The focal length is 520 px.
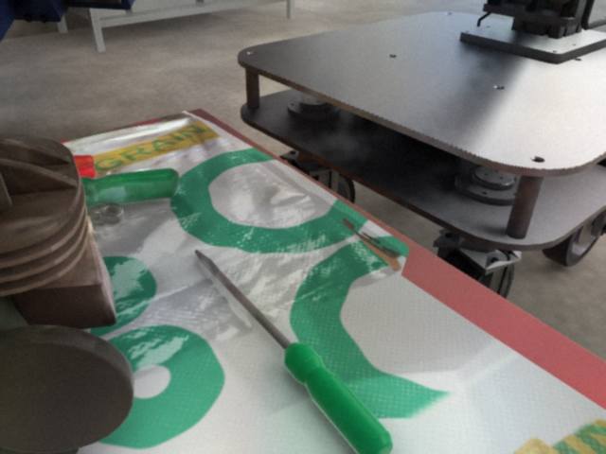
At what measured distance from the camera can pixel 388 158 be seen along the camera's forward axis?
2.169 ft

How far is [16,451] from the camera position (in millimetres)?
256

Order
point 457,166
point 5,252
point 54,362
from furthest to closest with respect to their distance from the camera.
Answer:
1. point 457,166
2. point 54,362
3. point 5,252

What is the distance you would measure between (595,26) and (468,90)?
0.26m

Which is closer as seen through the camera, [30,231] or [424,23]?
[30,231]

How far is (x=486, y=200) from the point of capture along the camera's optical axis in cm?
56.7

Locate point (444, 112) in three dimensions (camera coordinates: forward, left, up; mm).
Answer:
(572, -157, 128)

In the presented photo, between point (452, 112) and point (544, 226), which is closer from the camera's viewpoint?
point (544, 226)

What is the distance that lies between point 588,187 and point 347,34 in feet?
1.51

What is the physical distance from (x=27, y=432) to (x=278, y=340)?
145 millimetres

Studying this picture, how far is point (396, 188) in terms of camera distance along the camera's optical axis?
0.59m

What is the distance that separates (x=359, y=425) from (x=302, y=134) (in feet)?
1.67

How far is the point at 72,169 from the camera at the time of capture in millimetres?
246

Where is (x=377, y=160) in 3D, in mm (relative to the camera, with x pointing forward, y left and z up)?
(656, -95, 85)

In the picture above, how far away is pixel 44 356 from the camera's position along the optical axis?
0.22 m

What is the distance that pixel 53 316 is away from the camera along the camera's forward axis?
0.24 meters

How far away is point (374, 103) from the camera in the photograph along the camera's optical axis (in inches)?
23.25
